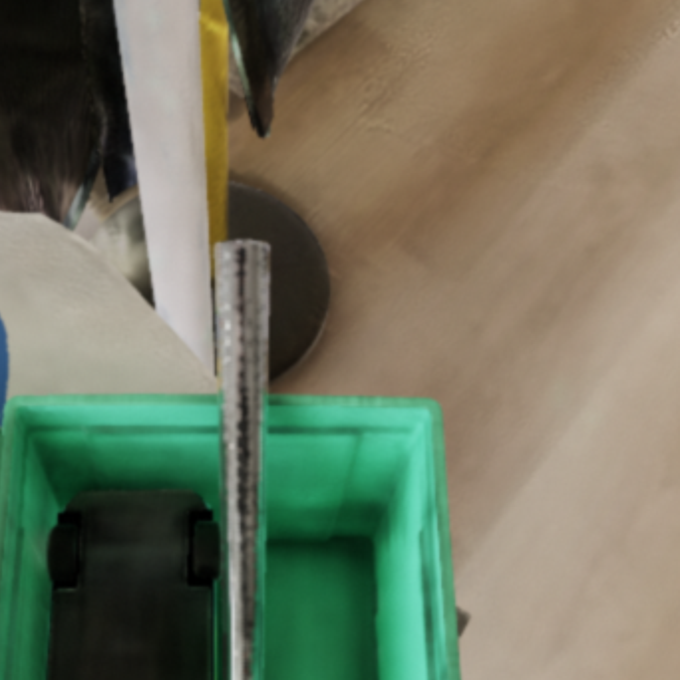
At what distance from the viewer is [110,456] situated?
18.8 cm

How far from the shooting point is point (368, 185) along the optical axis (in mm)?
1463

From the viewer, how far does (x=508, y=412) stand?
1.320 m

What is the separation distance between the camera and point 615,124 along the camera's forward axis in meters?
1.555

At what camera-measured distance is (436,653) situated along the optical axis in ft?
0.545

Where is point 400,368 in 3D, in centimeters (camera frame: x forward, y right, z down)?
(133.3, 7.4, 3.9)

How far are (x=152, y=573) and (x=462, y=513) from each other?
1.088 meters

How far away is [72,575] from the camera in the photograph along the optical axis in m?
0.188

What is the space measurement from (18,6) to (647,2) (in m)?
1.274

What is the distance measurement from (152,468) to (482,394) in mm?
1155

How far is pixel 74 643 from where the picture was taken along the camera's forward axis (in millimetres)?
183

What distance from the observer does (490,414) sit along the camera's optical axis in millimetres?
1316

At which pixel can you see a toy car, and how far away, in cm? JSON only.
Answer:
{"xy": [160, 605], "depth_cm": 18.7}

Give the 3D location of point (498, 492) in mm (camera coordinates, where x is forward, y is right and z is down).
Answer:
(1268, 188, 186)
